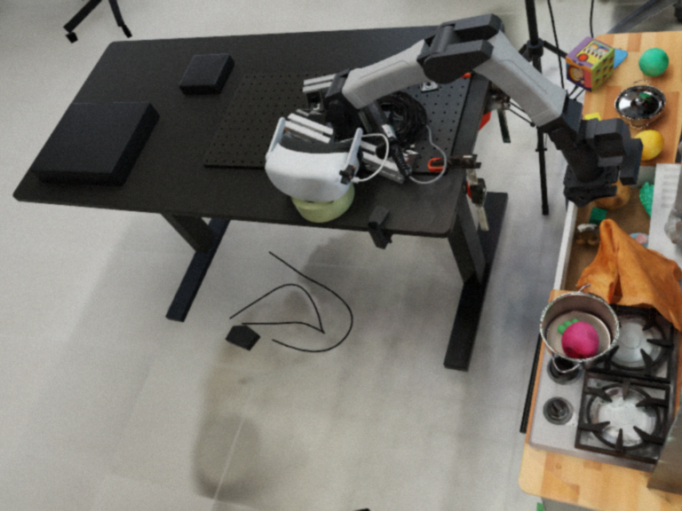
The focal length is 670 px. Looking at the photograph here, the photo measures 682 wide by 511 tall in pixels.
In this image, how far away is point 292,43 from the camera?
70.12 inches

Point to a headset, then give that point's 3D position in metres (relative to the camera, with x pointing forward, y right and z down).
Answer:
[289, 173], at (1.327, -0.103, -0.163)

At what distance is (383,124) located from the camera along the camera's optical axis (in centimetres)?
138.5

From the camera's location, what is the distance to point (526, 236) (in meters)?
2.063

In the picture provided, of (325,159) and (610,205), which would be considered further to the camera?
(610,205)

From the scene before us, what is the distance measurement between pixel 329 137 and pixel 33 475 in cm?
152.4

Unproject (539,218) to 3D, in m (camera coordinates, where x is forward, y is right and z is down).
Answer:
(2.082, 0.620, -0.115)

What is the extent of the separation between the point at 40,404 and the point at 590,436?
1.877 meters

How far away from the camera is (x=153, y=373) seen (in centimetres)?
222.1

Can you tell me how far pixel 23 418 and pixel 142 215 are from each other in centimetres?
86.0

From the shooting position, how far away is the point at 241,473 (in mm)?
1934

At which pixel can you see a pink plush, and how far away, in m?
(578, 341), 1.152 m

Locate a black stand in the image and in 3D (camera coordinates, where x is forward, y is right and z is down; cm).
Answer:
(533, 50), at (190.2, 54.8, -58.6)

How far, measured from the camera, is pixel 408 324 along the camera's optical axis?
2.025 m

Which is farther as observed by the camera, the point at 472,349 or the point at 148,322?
the point at 148,322

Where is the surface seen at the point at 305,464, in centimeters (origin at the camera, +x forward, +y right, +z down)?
(188.8, -10.2, 59.1)

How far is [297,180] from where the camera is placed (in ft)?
4.356

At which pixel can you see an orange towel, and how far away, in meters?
(656, 279), 1.178 meters

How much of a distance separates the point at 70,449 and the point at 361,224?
1.391m

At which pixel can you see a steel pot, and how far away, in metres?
(582, 303), 1.209 metres

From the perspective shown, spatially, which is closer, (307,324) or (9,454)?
(307,324)

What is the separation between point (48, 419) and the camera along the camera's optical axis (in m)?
2.255
